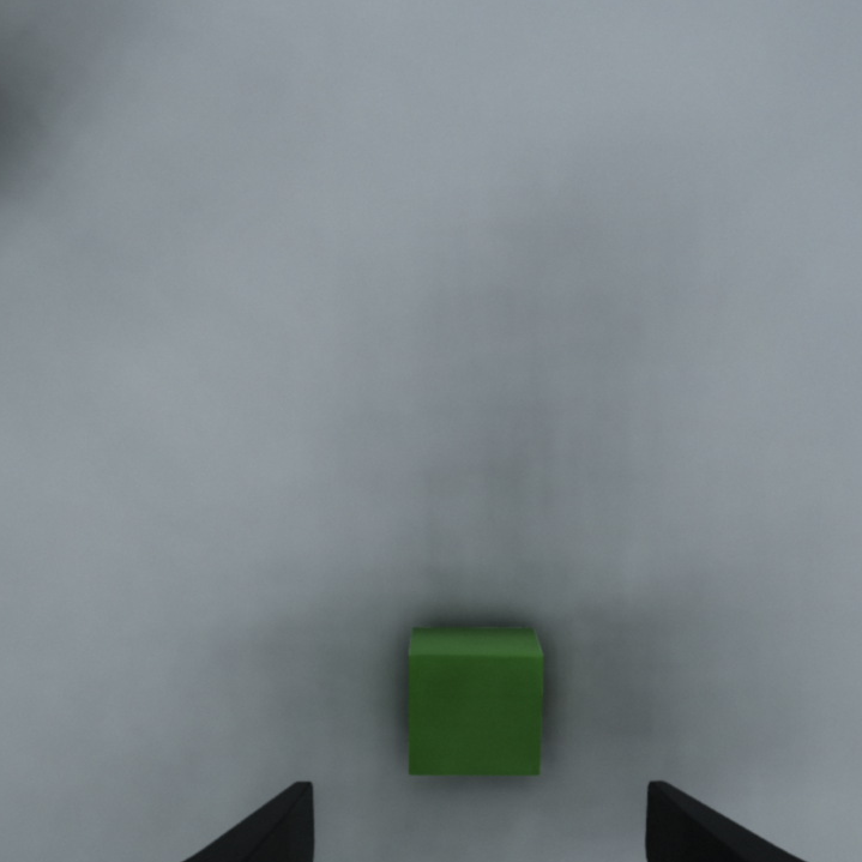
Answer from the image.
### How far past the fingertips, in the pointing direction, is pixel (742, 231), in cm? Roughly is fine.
About 4 centimeters

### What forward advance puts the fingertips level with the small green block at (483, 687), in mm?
About 28 millimeters

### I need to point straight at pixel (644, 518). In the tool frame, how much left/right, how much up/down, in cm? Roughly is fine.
Right 4 centimeters / up 4 centimeters

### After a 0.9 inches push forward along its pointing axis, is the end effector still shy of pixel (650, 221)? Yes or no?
Yes

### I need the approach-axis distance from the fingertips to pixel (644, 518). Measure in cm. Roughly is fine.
About 4 centimeters

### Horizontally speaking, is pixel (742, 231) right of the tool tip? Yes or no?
Yes

